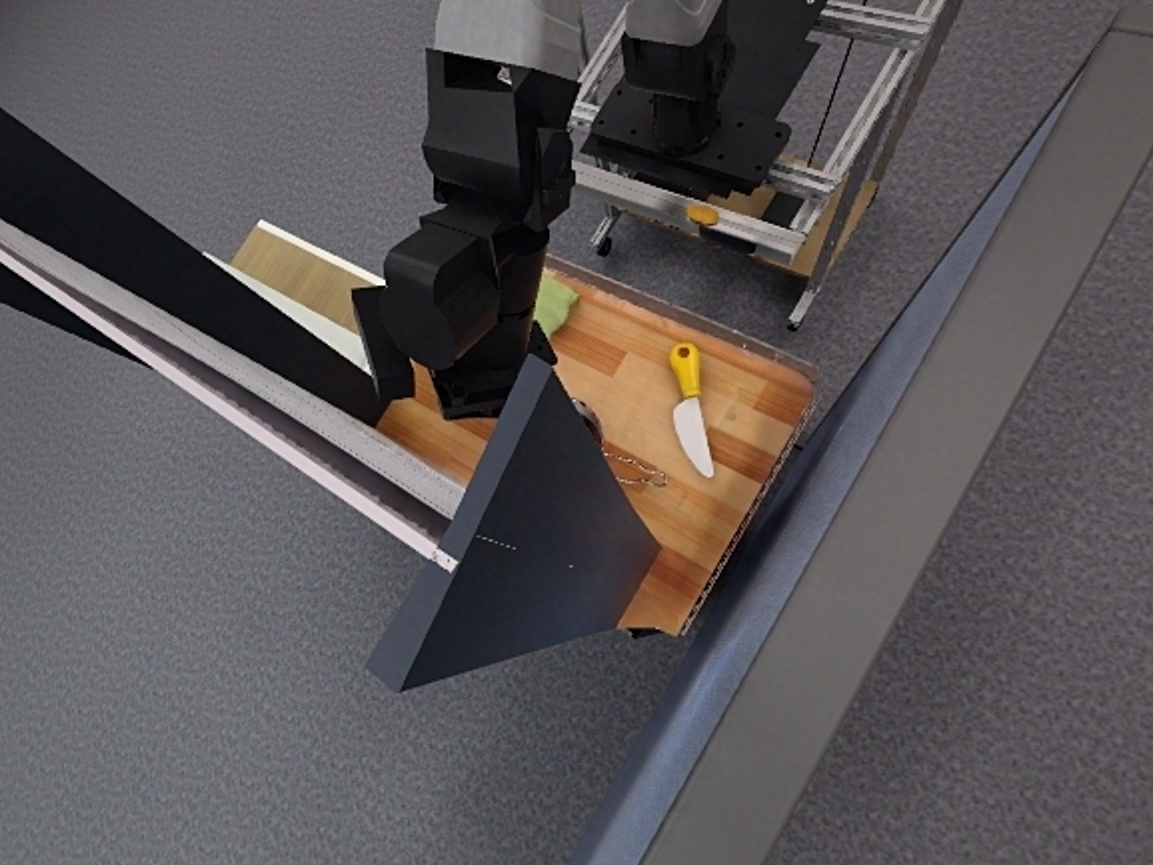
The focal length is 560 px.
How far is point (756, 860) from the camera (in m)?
0.250
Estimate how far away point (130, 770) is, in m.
1.298
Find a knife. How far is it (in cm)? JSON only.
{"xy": [684, 358], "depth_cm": 53.5}
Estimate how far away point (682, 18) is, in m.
0.426
